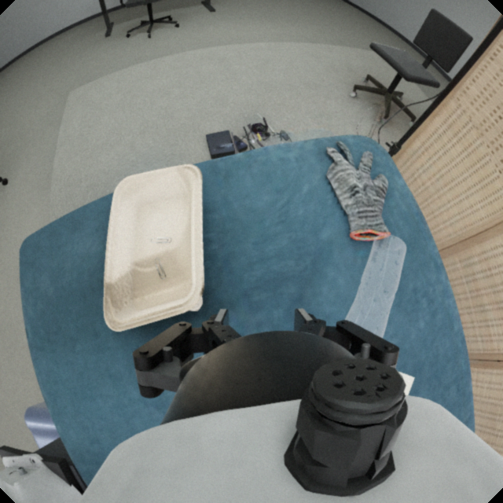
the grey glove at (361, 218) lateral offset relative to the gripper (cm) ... 15.6 to the right
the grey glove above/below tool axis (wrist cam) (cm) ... 10.5 up
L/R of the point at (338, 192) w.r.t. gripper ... right
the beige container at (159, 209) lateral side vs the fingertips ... left
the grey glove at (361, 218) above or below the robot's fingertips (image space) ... above
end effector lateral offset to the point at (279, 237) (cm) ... 2.9 to the right
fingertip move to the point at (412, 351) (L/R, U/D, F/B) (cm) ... 24.1 to the right, 9.8 down, 8.8 forward
